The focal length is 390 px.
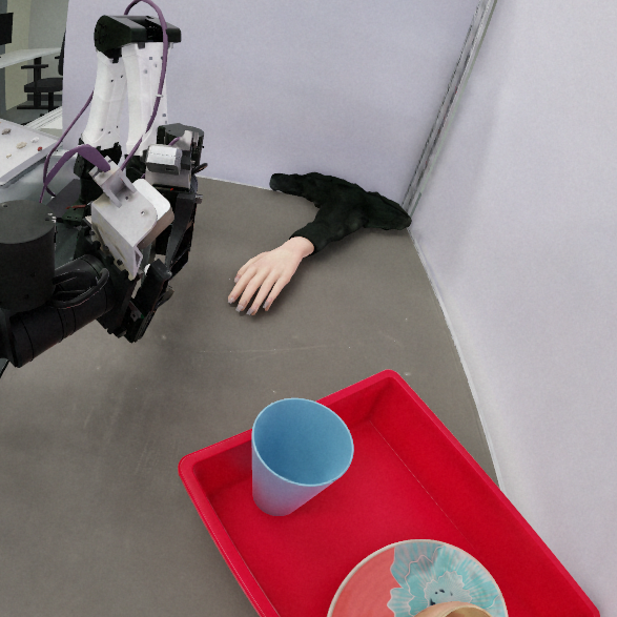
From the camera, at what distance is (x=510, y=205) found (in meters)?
0.654

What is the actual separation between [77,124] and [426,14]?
3.212ft

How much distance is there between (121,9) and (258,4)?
35.0 cm

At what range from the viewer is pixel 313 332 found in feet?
2.040

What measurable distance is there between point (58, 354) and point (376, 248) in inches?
27.38

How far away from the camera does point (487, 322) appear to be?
68.1 centimetres

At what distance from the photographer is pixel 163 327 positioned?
54.5 cm

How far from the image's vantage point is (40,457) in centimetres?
34.5

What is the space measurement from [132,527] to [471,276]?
2.423 ft

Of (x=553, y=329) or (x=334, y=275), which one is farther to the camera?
(x=334, y=275)

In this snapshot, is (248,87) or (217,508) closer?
(217,508)

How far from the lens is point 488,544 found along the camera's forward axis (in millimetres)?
381

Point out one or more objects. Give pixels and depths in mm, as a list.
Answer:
- blue cup [297, 457]: 394 mm
- black sleeve [347, 204]: 907 mm

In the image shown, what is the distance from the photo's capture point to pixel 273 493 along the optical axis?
1.045ft

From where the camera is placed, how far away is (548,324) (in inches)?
20.39

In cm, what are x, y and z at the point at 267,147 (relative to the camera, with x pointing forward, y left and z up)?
(97.7, 10.8, 43.2)

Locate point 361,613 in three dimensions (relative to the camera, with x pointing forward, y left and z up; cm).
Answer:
(29.9, -5.5, -30.1)

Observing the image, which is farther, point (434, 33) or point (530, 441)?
point (434, 33)
